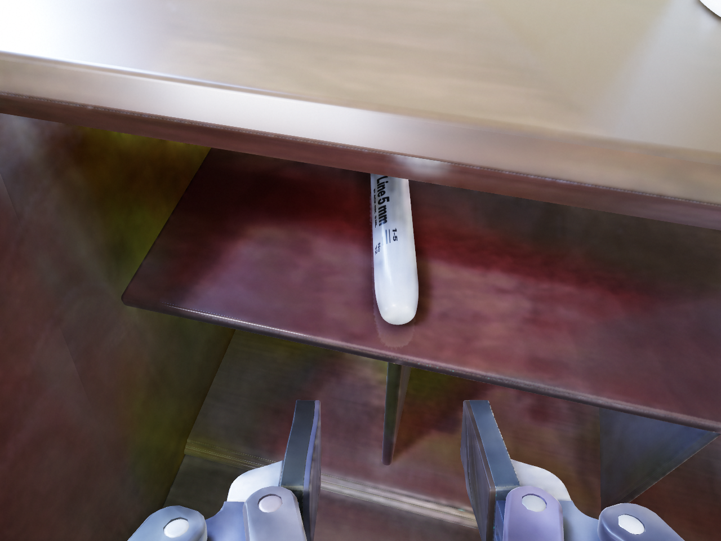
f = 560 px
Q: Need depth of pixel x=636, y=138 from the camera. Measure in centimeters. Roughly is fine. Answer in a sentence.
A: Pixel x=636, y=138 has a depth from the camera of 12 centimeters.
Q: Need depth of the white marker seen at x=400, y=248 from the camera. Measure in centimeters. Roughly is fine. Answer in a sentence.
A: The white marker seen at x=400, y=248 has a depth from the camera of 23 centimeters.
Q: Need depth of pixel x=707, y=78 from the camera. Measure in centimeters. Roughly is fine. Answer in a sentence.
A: Pixel x=707, y=78 has a depth from the camera of 13 centimeters.
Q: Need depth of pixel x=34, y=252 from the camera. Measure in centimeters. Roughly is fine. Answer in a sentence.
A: Pixel x=34, y=252 has a depth from the camera of 18 centimeters.
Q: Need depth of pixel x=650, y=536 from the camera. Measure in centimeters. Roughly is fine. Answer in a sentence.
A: Pixel x=650, y=536 has a depth from the camera of 11 centimeters.
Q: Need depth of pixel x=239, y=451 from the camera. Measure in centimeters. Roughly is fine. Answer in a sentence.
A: Pixel x=239, y=451 has a depth from the camera of 33 centimeters.
